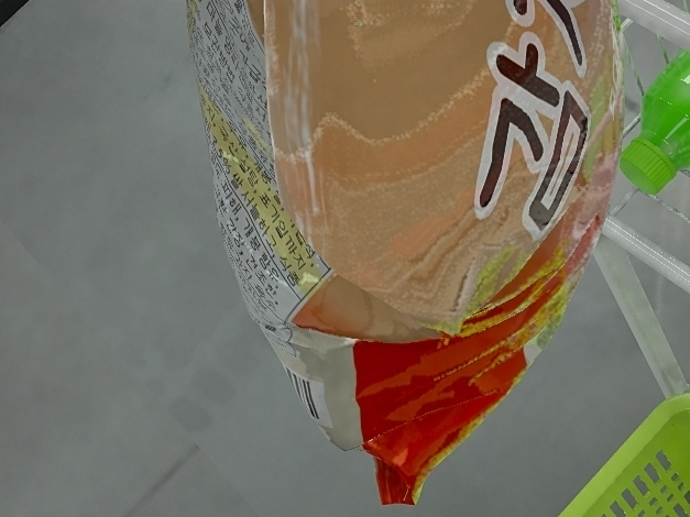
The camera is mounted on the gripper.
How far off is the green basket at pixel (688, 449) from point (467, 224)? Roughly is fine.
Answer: 31 in
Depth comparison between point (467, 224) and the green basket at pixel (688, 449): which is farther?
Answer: the green basket at pixel (688, 449)
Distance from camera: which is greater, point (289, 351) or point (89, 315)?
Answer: point (89, 315)
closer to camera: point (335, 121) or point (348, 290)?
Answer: point (335, 121)
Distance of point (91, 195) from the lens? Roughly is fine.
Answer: 60 in
